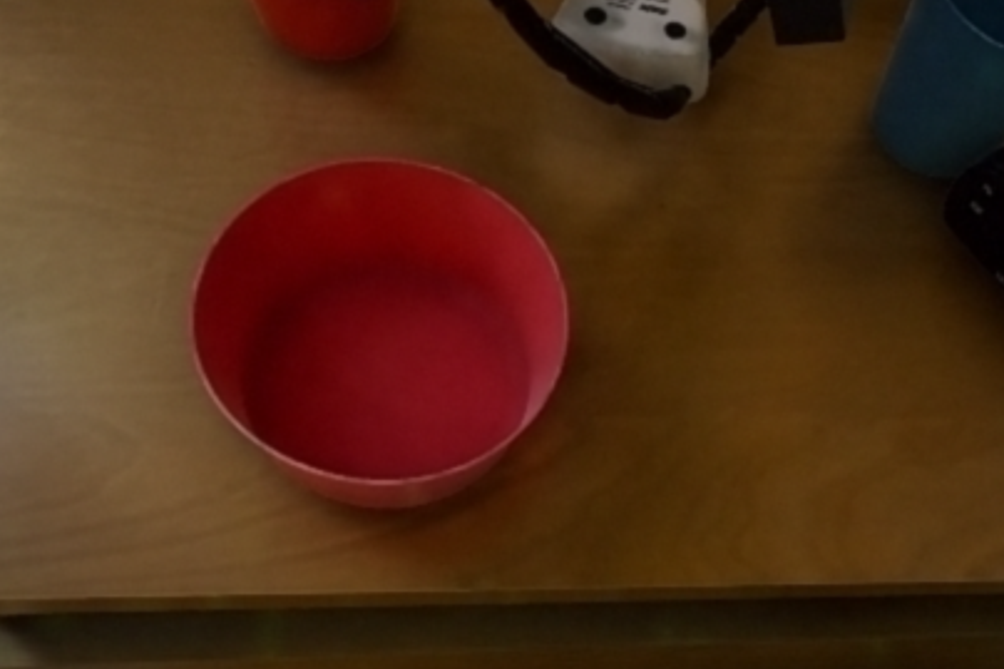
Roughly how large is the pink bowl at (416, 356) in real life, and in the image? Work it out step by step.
Real size: about 11.9 cm
Edge pixels: (250, 201), (511, 443)
Apparent size = sqrt((511 - 250)^2 + (443 - 201)^2) = 356 px
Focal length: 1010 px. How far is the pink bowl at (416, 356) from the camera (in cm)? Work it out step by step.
Distance from the camera = focal length * real size / apparent size = 1010 * 11.9 / 356 = 33.8 cm
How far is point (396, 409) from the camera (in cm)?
36.2
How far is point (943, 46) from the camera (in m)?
0.38
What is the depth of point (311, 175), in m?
0.34
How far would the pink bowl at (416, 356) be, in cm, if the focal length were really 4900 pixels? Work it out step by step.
Distance from the camera = focal length * real size / apparent size = 4900 * 11.9 / 356 = 163.8 cm
